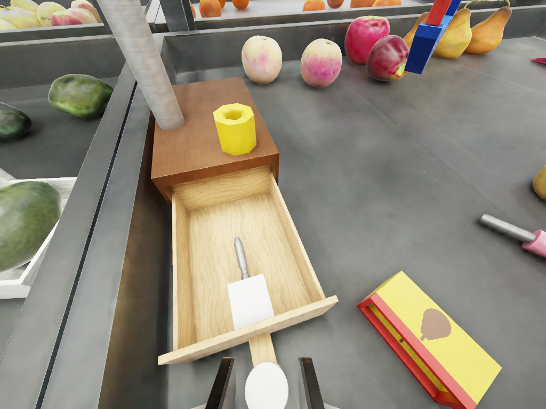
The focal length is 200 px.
**Question:** Tell me how to nudge the arm so it's aiming right at the yellow box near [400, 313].
A) left 10 centimeters / up 1 centimeter
B) right 10 centimeters / up 1 centimeter
**Answer:** B) right 10 centimeters / up 1 centimeter

**Question:** displacement to the silver rod near [239, 254], fingertip origin, gripper axes
A) left 3 centimeters / up 5 centimeters / forward 6 centimeters
B) right 3 centimeters / down 5 centimeters / forward 6 centimeters
C) left 3 centimeters / down 5 centimeters / forward 6 centimeters
D) right 3 centimeters / up 5 centimeters / forward 6 centimeters
**Answer:** A) left 3 centimeters / up 5 centimeters / forward 6 centimeters

**Question:** gripper has to go right for pixel [346, 105]?
A) Yes
B) No
**Answer:** A) Yes

**Question:** How far should the hand move laterally to line up with pixel [136, 314]?
A) right 9 centimeters
B) left 9 centimeters
**Answer:** B) left 9 centimeters

**Question:** What's the approach distance from the fingertips to the yellow box?
A) 4 centimeters
B) 2 centimeters
**Answer:** A) 4 centimeters

**Question:** Operator here: in the gripper camera, should I jog up or down to aim at pixel [136, 314]?
A) down
B) up
**Answer:** B) up

